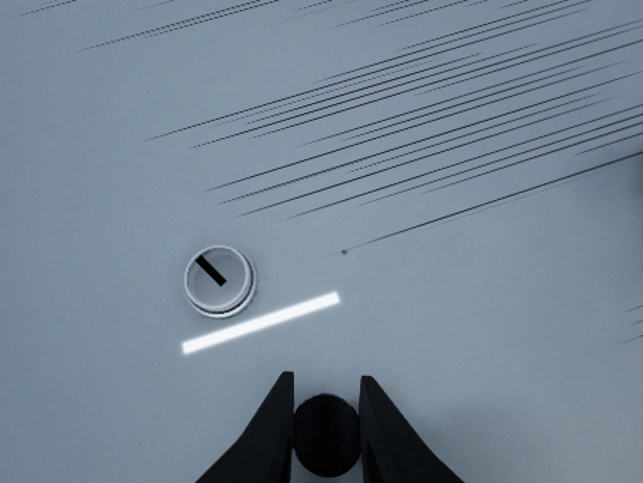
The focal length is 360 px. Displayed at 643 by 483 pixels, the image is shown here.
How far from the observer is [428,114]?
177mm

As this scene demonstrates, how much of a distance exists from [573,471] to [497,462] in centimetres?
2.3

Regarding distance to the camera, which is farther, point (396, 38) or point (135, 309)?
point (396, 38)

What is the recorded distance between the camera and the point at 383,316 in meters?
0.143

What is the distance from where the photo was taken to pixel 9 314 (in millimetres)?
137

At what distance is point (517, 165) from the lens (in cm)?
16.8

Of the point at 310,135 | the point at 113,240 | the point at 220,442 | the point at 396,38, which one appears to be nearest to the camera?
the point at 220,442

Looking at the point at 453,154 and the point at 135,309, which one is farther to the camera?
the point at 453,154

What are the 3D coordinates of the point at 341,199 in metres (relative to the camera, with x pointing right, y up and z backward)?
(0.008, 0.019, -0.160)

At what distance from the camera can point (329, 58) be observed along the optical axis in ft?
0.618

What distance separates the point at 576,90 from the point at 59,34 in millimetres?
283

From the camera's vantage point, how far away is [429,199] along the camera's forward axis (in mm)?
161

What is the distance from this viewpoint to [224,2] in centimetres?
20.3

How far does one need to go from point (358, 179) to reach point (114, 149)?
12.0 centimetres

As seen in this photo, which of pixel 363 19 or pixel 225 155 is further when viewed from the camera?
pixel 363 19

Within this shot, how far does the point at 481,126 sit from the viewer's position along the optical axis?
0.574 ft

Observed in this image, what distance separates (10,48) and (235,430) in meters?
0.245

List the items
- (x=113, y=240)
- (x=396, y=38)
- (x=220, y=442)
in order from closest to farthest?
(x=220, y=442) → (x=113, y=240) → (x=396, y=38)

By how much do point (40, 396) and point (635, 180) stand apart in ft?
0.840

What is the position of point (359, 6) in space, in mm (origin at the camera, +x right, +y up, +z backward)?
(21, 136, -203)

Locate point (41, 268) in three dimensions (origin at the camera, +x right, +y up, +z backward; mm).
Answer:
(-122, -11, -144)

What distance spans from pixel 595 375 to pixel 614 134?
4.25 inches

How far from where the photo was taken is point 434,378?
0.446 feet
